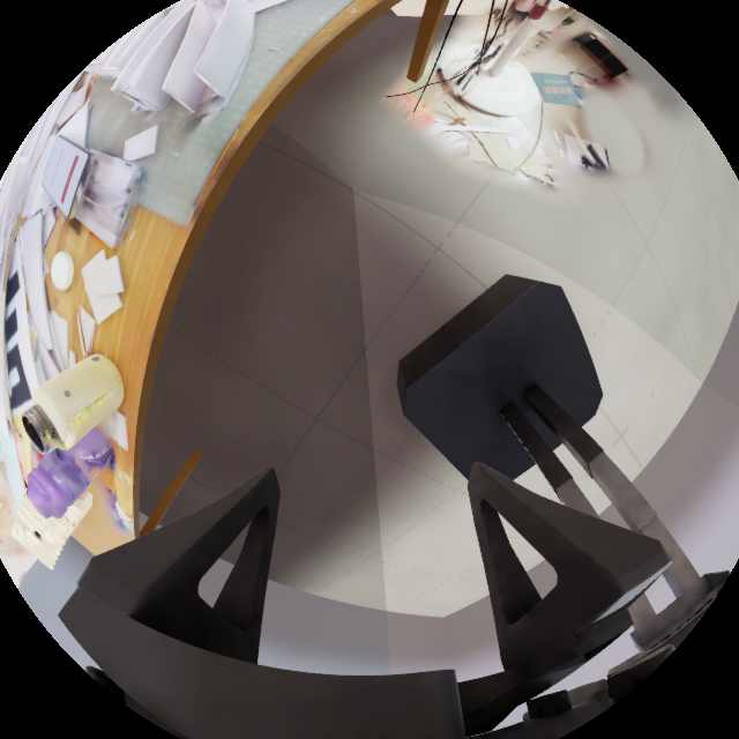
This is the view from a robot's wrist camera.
Q: Say the depth of the purple container located at x=66, y=468. [cm] Roughly is fine. Reply in plain English.
A: The camera is separated from the purple container located at x=66, y=468 by 21 cm.
Q: The surface at x=476, y=400 is less than 100 cm from camera, true? (yes/no)
A: yes
Q: The small white rectangular card located at x=149, y=143 nearer to the lens than the standing fan located at x=495, y=89? (yes/no)
A: yes
Q: Is the surface at x=605, y=477 at a shallower depth than the surface at x=199, y=225? (yes/no)
A: no
Q: The purple container located at x=66, y=468 to the grey cutting mat located at x=193, y=168, how far? [cm] Roughly is fine. Reply in plain English.
A: distance from the purple container located at x=66, y=468 to the grey cutting mat located at x=193, y=168 is roughly 40 cm
